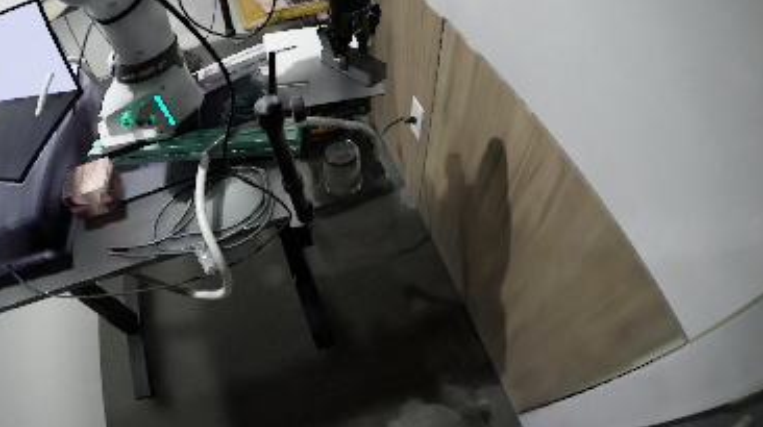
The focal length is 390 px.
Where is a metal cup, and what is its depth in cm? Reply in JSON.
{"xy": [347, 161], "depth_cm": 57.4}
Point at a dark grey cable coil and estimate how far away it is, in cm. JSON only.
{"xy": [209, 265], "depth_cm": 50.3}
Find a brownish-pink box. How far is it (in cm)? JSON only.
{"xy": [88, 188], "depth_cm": 52.2}
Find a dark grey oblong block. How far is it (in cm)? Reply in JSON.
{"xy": [376, 69], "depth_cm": 66.0}
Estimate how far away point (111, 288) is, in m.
1.412
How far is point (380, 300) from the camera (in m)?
1.437
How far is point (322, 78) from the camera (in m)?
0.720
